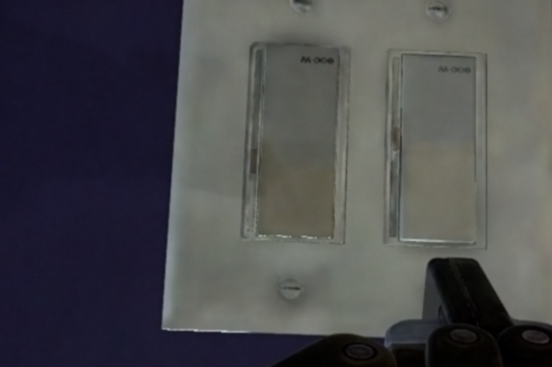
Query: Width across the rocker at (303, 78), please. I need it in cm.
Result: about 2.4 cm
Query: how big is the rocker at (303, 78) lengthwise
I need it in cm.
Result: about 6.3 cm
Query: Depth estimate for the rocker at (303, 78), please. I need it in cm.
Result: about 24.6 cm
